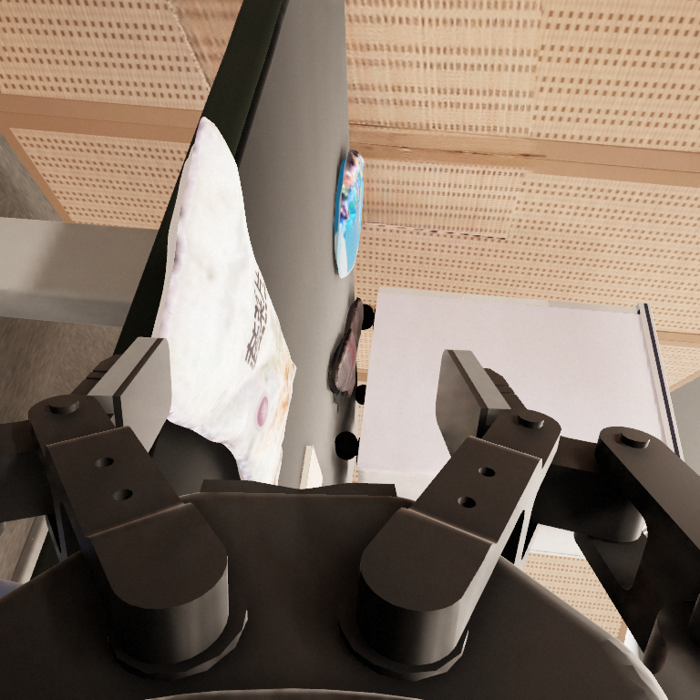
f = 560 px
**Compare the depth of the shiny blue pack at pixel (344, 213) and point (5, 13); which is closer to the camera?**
the shiny blue pack at pixel (344, 213)

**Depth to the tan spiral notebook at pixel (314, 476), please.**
around 0.665 metres

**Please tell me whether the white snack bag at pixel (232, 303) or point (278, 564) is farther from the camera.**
the white snack bag at pixel (232, 303)

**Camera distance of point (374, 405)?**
around 0.984 metres

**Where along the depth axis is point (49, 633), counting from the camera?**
around 0.061 metres

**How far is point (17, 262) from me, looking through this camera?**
around 0.486 metres

